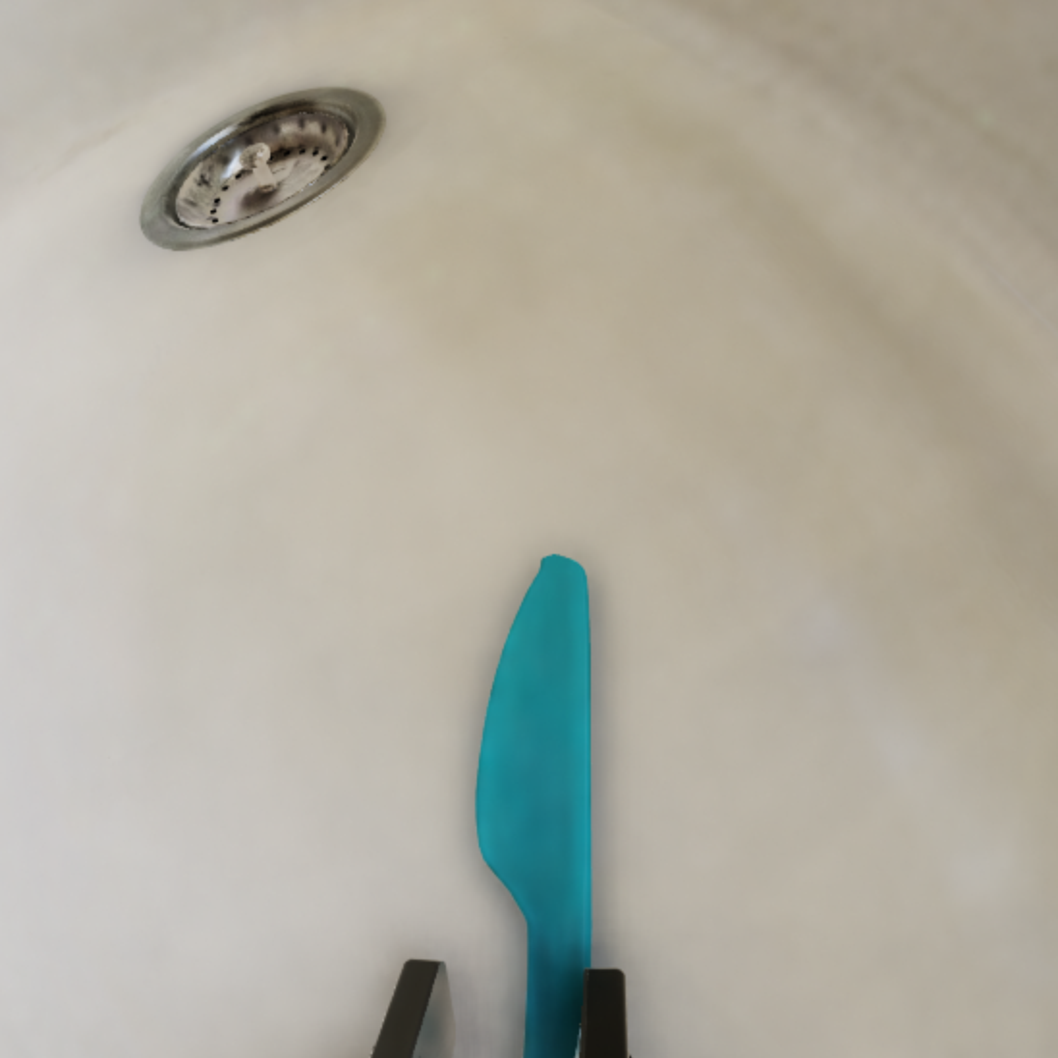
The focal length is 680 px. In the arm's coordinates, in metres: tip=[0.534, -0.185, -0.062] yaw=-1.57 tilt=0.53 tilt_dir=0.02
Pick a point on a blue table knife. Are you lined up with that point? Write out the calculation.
Blue table knife: at (549, 792)
Spot straight below the gripper: (525, 982)
Offset right in the image: about 0.005 m
Offset up in the image: about 0.040 m
Image right, in the arm's axes = (cos(yaw), sin(yaw)) = (cos(-1.57), sin(-1.57)) = (0.001, -1.000)
Image up, in the arm's axes = (-sin(yaw), cos(yaw)) = (1.000, 0.001)
Move = offset right * image right + offset up * image up = 0.005 * (0.001, -1.000) + 0.040 * (1.000, 0.001) = (0.040, -0.005) m
New position = tip + move = (0.534, -0.185) + (0.040, -0.005) = (0.574, -0.190) m
Length of the move = sqrt(0.040^2 + (-0.005)^2) = 0.040 m
Lined up (within 0.02 m)? 0.040 >= 0.02, so no
